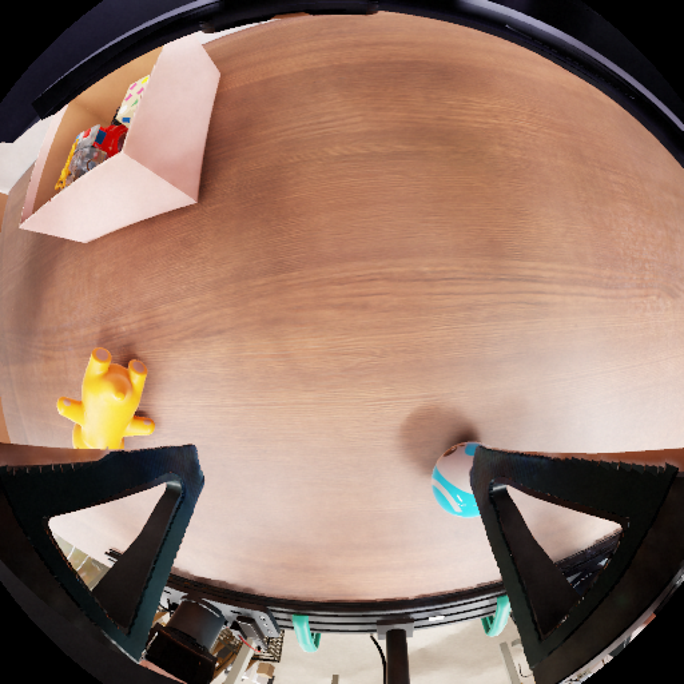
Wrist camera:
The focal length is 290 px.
Depth check: is the point at (42, 311) in front of the point at (432, 173) from the camera's point of view? Return a boolean.
false
How far apart are the point at (134, 187) and the point at (287, 143) in real space, point to point? Measure in centimeters.
13.7 centimeters
Estimate how far from the lens the point at (287, 143) is. Measure in centimeters.
21.0 centimeters
